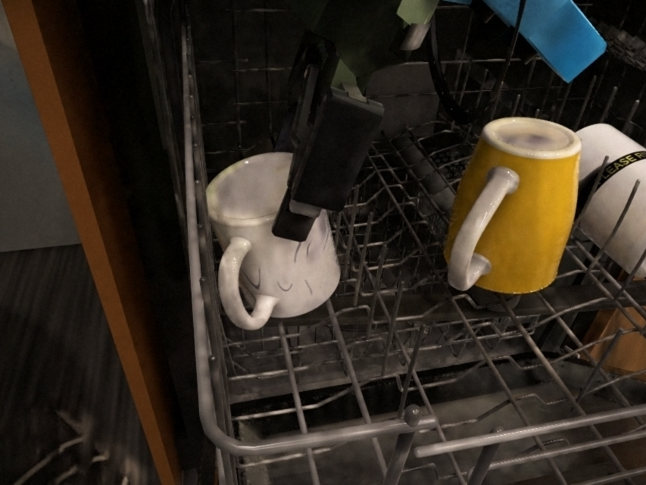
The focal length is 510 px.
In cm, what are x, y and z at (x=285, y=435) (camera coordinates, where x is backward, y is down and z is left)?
(-66.7, 25.4, 5.0)

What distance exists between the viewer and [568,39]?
0.747ft

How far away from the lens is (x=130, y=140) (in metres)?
0.465

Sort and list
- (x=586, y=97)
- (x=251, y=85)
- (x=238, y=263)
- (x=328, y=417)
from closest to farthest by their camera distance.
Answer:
(x=238, y=263) → (x=586, y=97) → (x=328, y=417) → (x=251, y=85)

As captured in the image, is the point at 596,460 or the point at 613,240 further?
the point at 596,460

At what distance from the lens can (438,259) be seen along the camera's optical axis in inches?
43.72

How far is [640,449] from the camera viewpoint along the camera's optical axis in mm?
505

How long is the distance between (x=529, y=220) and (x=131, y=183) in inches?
14.25

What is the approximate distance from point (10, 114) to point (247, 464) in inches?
43.81

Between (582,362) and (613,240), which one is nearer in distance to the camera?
(613,240)

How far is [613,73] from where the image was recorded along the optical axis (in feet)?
2.127

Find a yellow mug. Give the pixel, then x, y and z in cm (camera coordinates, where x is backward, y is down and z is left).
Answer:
(531, 190), at (-33.0, -3.4, -13.5)

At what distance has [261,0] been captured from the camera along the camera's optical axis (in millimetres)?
891

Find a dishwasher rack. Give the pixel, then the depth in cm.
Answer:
(413,80), 59.1 cm

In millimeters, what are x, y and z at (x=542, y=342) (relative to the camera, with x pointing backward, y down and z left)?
(-839, 164, -361)

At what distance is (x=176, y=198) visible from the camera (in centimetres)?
49.9

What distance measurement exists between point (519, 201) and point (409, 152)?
11.59 inches

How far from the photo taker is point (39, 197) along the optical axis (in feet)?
4.074

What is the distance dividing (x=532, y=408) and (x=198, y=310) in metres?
0.619
